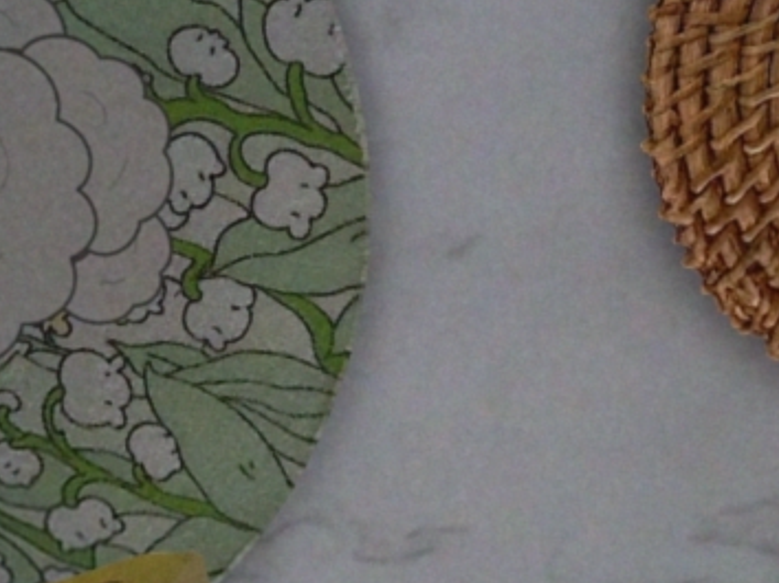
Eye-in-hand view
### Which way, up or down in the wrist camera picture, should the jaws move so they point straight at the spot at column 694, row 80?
Up.

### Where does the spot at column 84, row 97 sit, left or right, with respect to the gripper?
Left.

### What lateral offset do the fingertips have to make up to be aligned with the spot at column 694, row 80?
1.3 in to the right.

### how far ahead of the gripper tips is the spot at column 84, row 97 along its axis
Approx. 3.4 in.

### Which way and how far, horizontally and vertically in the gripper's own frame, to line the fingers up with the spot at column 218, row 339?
1.7 in to the left; 0.8 in down.

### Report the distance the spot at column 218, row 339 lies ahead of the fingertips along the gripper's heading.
Approx. 3.0 in.

